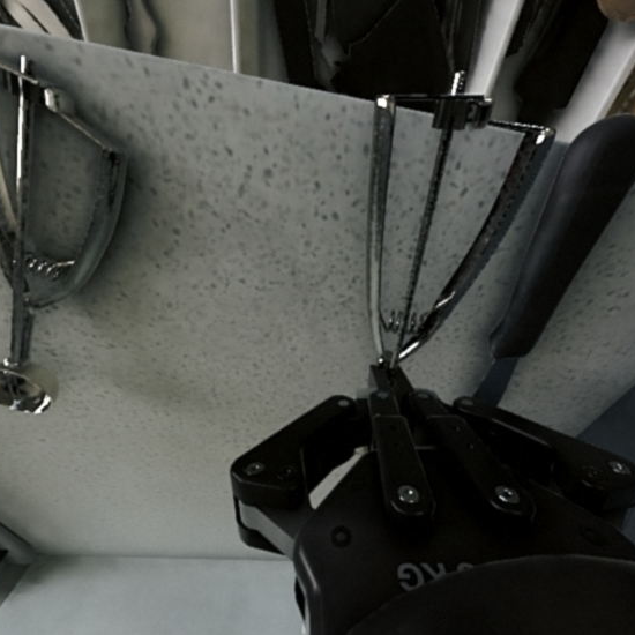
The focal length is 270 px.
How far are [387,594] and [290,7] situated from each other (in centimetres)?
33.4

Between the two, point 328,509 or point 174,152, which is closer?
point 328,509

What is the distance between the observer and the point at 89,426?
10.19 inches

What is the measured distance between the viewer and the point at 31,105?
134 mm

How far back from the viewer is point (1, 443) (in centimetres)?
27.7

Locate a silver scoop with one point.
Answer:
[448,110]

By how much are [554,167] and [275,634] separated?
2.067 feet

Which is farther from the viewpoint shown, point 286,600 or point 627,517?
point 286,600

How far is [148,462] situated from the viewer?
28.8 centimetres

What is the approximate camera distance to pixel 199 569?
0.427 m

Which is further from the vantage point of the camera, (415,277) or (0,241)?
(0,241)

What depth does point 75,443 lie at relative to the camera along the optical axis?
0.898 ft

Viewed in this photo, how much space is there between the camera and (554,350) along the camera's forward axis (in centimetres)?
19.2

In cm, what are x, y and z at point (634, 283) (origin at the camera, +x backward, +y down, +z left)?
(-16.3, -2.0, -21.1)

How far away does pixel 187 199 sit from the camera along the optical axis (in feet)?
0.512

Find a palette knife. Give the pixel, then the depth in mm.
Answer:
(550,270), 144 mm

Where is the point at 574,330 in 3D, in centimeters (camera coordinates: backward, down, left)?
(-18.3, 1.2, -19.2)

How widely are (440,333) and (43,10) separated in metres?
0.357

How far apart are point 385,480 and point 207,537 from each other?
0.474 metres
